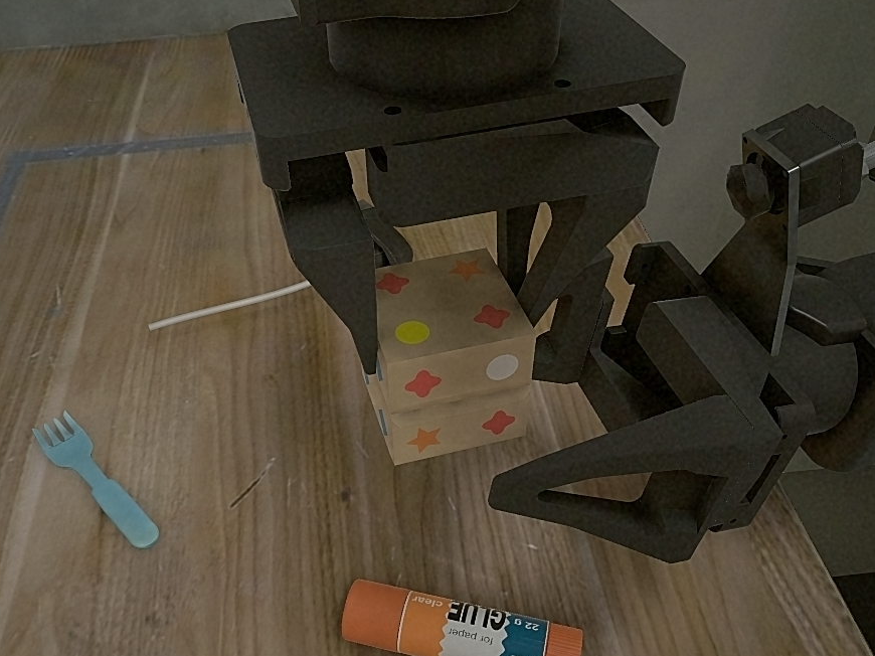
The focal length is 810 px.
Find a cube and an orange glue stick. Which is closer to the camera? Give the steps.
Cube: at (442, 353), depth ~ 24.2 cm
Orange glue stick: at (507, 650), depth ~ 33.3 cm
Depths: 24.2 < 33.3
Answer: cube
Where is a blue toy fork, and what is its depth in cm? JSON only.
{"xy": [124, 511], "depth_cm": 41.5}
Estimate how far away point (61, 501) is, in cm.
42.7
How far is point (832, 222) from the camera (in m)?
1.09
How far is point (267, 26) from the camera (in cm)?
21.5
